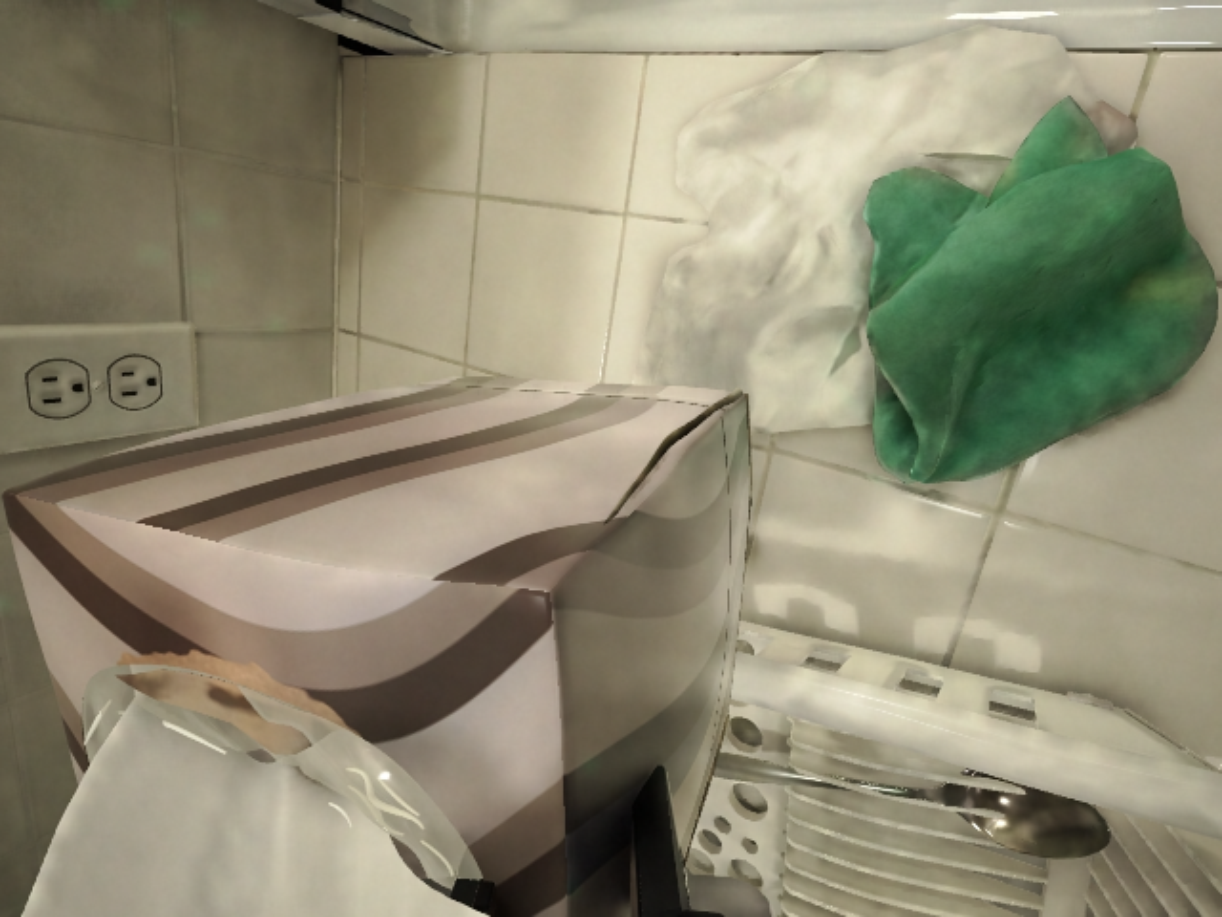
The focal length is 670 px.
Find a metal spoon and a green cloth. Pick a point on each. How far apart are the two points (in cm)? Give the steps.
Metal spoon: at (1026, 822), depth: about 30.8 cm
Green cloth: at (1005, 327), depth: about 27.4 cm
Gap across the image: about 22.3 cm
Depth gap = 30.8 - 27.4 = 3.4 cm
Distance = sqrt(gap across the image^2 + depth gap^2) = sqrt(22.3^2 + 3.4^2) = 22.6 cm
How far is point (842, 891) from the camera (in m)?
0.361
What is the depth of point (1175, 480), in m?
0.275
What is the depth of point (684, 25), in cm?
35.3
